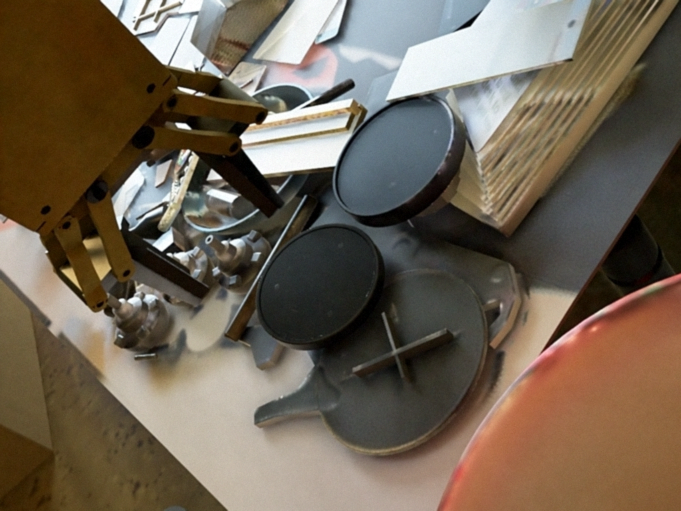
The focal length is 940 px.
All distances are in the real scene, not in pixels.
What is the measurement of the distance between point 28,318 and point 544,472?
4.214ft

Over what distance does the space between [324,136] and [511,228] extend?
14.0 centimetres

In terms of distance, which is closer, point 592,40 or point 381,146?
point 592,40

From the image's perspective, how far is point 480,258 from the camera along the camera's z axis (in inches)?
18.23

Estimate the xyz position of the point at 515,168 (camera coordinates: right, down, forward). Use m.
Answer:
(0.086, -0.043, 0.463)

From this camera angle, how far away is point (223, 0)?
2.350 feet

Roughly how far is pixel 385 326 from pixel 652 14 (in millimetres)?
200

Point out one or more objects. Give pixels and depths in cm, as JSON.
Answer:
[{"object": "dark disc", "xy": [406, 347], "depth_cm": 45.0}, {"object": "black round lid", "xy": [393, 177], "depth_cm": 48.6}]

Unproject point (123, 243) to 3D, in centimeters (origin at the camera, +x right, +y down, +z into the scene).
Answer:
(-9.6, -0.5, 41.7)

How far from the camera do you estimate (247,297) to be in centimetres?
54.6

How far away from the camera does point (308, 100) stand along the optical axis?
0.604 metres

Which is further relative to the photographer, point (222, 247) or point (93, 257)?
point (222, 247)

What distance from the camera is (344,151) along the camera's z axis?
1.706ft

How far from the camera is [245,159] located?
455 mm

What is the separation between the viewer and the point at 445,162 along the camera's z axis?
1.526ft

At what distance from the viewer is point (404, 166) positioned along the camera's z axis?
48.5 cm

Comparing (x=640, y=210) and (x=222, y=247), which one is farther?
(x=640, y=210)

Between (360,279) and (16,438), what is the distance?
871 millimetres
